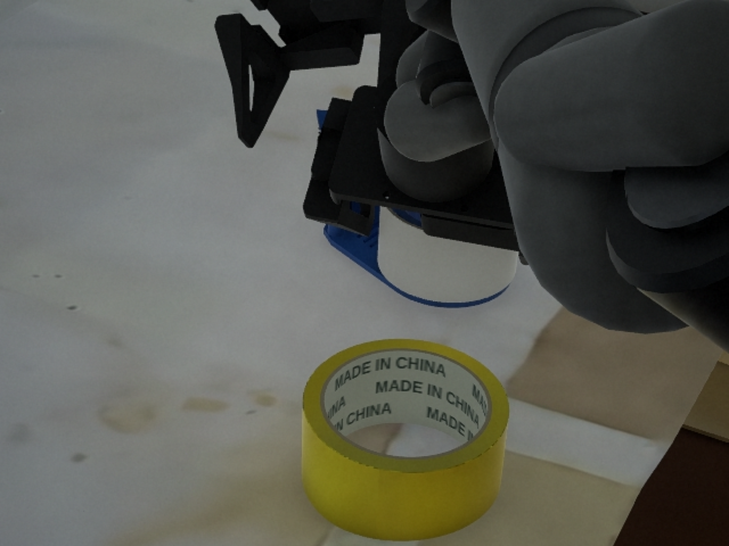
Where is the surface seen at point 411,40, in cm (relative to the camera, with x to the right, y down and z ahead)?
(2.8, -13.7, 84.9)

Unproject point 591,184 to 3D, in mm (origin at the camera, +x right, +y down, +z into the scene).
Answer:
(56, -22, 357)

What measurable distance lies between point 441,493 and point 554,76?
33.1 centimetres

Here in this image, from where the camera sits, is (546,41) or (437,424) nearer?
(546,41)

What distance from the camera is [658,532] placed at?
53.64 inches

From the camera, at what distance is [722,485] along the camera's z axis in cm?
142.0

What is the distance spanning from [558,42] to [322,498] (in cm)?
31.1

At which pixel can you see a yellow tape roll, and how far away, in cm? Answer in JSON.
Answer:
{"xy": [449, 379], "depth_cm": 70.0}

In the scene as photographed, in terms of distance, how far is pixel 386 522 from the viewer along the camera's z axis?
647mm

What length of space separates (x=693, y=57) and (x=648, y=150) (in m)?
0.03

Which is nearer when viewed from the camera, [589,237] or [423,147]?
[589,237]

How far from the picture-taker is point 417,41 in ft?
2.21

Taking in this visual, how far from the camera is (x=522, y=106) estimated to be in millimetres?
360

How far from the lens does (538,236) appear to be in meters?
0.37

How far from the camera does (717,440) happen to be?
58.02 inches

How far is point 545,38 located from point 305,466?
30.6 cm

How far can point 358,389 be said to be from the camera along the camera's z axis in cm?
70.4

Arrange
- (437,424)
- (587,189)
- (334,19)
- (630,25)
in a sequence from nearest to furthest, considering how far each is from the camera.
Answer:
(630,25) < (587,189) < (437,424) < (334,19)
